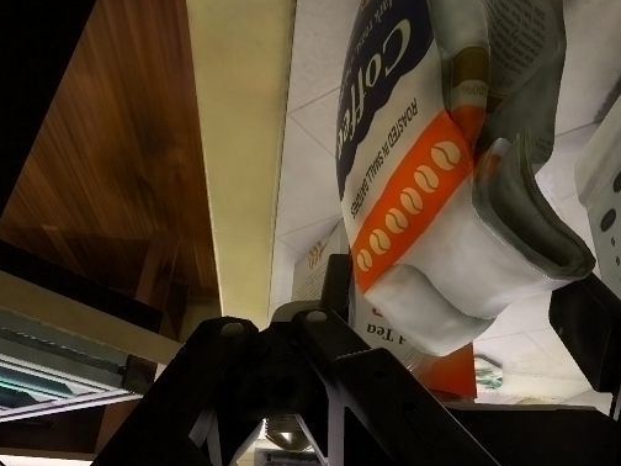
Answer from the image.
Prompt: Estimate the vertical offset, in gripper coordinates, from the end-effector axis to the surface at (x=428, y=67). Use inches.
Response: Move 2.5 in up.

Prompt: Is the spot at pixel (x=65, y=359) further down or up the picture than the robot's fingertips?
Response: In the picture, the spot at pixel (x=65, y=359) appears further down.

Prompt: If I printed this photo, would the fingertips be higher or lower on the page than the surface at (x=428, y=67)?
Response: In the photo, the fingertips appear lower than the surface at (x=428, y=67).

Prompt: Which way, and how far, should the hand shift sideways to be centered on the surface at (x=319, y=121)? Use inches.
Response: It comes to 2.1 in to the left.

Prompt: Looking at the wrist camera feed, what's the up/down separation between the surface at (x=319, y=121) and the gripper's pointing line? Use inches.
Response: Nudge it 0.9 in up.

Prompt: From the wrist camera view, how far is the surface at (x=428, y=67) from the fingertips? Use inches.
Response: roughly 2.7 in

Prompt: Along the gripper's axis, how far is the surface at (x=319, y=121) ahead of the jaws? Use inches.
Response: That'd be 7.3 in.

